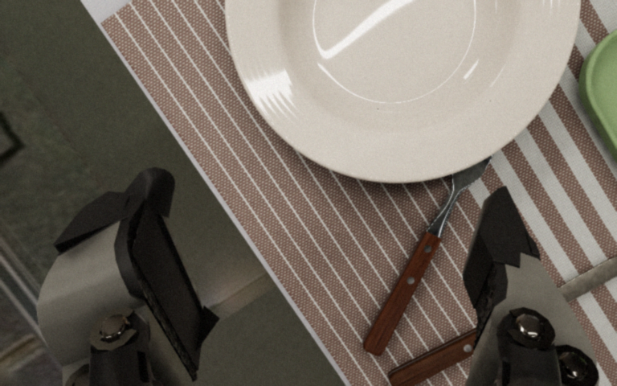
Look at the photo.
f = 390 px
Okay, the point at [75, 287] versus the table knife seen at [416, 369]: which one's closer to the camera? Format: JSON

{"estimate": "point at [75, 287]"}

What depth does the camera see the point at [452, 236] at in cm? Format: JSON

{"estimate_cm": 28.8}

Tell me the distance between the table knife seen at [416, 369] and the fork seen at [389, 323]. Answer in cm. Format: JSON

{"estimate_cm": 4.0}

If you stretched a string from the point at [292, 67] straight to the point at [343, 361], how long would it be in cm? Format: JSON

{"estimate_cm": 21.8}

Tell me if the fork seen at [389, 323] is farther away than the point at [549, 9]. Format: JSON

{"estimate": true}

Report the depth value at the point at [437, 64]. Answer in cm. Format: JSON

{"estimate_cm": 26.5}

